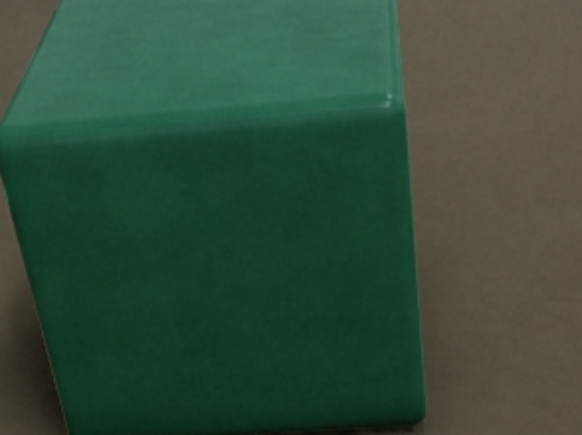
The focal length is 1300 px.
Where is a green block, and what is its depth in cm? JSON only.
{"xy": [284, 263], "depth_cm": 16.2}
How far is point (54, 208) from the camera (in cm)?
16.0
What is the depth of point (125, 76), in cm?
16.5
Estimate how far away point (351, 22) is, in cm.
17.1
